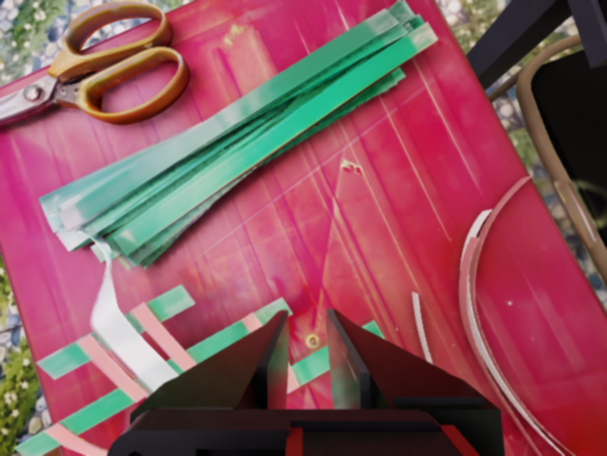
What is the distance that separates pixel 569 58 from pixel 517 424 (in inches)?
21.12

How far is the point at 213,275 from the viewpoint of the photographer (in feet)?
0.591

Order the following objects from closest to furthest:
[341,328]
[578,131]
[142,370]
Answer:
[341,328] → [142,370] → [578,131]

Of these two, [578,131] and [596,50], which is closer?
[596,50]

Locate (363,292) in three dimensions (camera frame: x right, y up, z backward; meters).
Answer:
(0.049, -0.052, -0.175)

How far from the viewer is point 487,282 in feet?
0.561

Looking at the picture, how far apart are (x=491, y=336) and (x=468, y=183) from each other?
0.122 m

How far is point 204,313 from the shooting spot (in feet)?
0.584

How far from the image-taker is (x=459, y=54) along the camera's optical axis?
0.610ft

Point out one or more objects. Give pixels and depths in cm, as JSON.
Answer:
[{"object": "brown handled scissors", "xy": [84, 26], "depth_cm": 18.9}, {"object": "green strip", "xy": [347, 62], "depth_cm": 17.0}]

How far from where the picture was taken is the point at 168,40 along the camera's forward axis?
18.8 cm

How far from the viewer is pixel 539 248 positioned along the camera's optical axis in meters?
0.171

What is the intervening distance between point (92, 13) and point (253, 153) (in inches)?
7.55

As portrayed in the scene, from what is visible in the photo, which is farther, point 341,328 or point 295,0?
point 295,0

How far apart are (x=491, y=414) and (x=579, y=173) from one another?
0.503m

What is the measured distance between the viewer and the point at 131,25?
759mm

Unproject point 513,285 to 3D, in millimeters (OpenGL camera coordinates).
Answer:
(166, -45, -170)

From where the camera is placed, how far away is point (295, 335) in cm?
17.4
